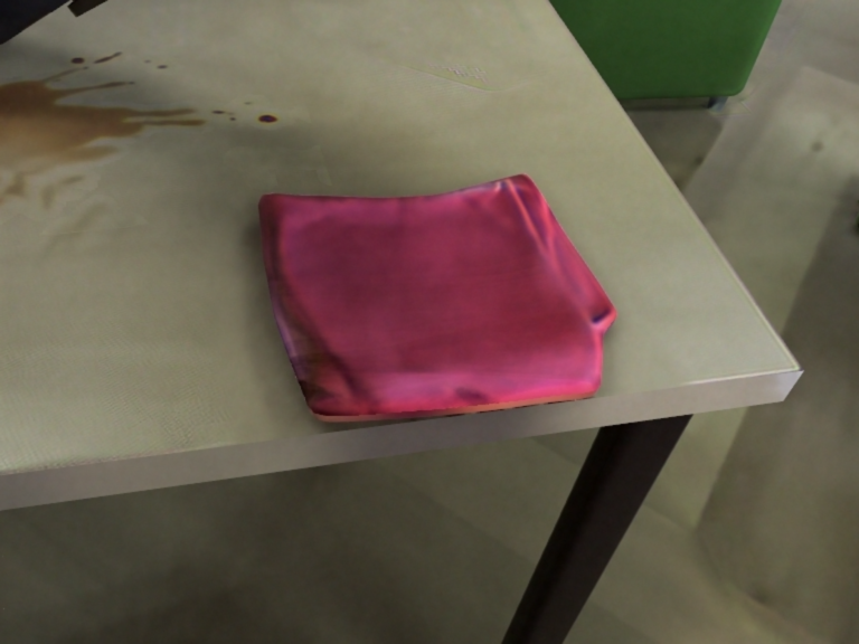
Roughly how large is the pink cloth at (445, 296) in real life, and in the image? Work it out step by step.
True size ≈ 16.5 cm
Endpoints: (273, 310), (601, 285)
Apparent size = √((601 − 273)² + (310 − 285)²) = 329 px
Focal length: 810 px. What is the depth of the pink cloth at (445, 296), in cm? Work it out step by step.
Depth = focal length × true size / apparent size = 810 × 16.5 / 329 = 40.6 cm
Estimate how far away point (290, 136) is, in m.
0.493
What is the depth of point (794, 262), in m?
1.654
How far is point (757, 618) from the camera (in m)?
1.116
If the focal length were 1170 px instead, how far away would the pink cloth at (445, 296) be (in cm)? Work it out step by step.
Depth = focal length × true size / apparent size = 1170 × 16.5 / 329 = 58.7 cm
